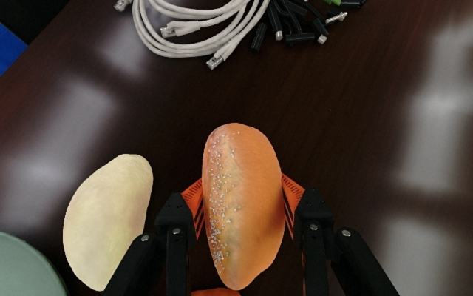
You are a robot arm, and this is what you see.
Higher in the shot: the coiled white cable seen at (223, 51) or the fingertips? The coiled white cable seen at (223, 51)
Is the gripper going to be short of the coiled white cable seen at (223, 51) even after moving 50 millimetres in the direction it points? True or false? True
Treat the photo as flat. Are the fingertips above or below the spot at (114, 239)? Above
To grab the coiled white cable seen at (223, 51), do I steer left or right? Left
